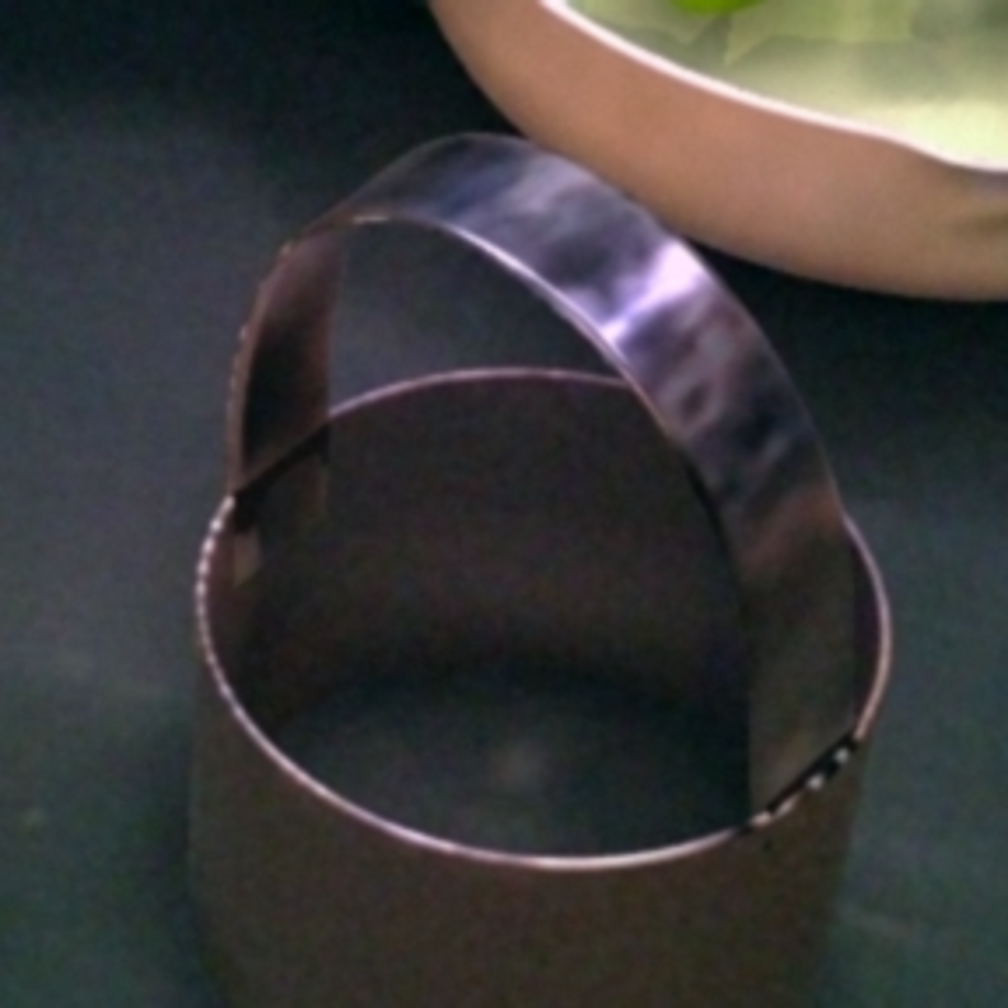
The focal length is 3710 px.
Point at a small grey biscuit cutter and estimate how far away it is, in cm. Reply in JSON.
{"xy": [614, 498], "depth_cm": 31.7}
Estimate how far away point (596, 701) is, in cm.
33.0
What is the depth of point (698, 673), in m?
0.325
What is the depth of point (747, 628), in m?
0.262
